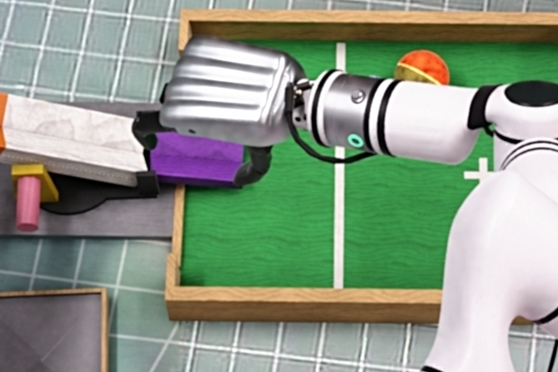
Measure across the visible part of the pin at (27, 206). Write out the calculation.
Actual span ≈ 5.0 cm
Endpoints: (27, 231), (29, 176)
Apparent span = √((29 - 27)² + (231 - 176)²) = 55 px
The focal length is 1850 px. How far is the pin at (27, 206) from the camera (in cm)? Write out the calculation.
Distance = focal length × actual span / apparent span = 1850 × 5.0 / 55 = 168.2 cm
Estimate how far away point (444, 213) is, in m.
1.73
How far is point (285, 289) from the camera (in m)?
1.65
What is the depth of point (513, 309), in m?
1.11
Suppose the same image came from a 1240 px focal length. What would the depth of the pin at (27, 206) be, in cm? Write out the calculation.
Distance = focal length × actual span / apparent span = 1240 × 5.0 / 55 = 112.7 cm
